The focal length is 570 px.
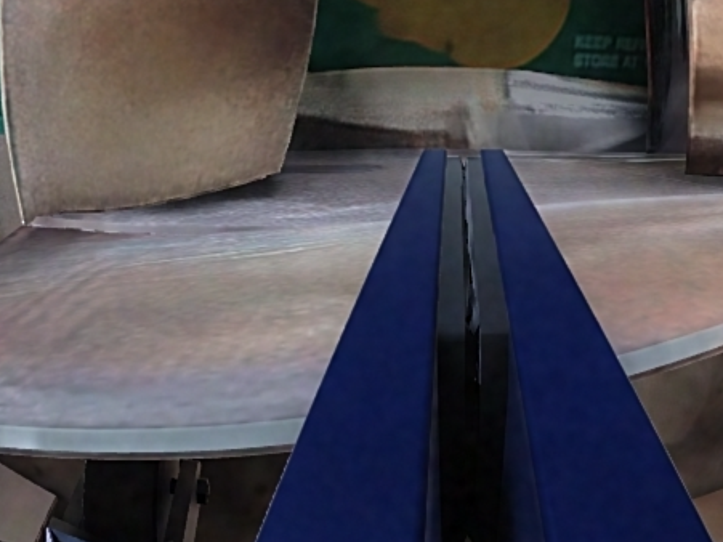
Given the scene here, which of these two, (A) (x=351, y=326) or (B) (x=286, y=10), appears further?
(B) (x=286, y=10)

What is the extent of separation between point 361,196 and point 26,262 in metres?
0.13

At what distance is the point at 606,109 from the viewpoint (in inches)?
14.77

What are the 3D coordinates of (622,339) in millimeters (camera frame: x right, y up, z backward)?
(37, -11, -76)

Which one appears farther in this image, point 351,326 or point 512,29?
point 512,29

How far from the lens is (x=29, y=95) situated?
0.581 feet

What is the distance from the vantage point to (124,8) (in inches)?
7.08

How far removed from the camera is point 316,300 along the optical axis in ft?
0.35

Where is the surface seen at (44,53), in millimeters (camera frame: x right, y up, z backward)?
(-119, 72, -176)

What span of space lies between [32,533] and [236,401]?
50.1 cm

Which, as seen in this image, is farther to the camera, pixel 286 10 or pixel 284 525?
pixel 286 10

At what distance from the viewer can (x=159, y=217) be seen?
7.82 inches

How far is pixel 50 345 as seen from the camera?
0.319 feet

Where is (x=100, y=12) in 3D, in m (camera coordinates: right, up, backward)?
(-0.099, 0.088, -0.177)

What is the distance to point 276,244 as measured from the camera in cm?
15.2

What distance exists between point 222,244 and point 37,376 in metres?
0.08

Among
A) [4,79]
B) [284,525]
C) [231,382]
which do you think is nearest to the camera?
[284,525]

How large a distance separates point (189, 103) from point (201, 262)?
88 millimetres

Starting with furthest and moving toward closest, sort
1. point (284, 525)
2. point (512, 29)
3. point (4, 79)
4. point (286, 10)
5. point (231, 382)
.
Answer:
1. point (512, 29)
2. point (286, 10)
3. point (4, 79)
4. point (231, 382)
5. point (284, 525)

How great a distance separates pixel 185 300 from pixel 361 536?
9.8 centimetres

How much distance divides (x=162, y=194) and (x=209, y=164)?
0.02 m

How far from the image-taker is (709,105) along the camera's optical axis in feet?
0.76

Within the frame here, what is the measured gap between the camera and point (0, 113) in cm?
36.0
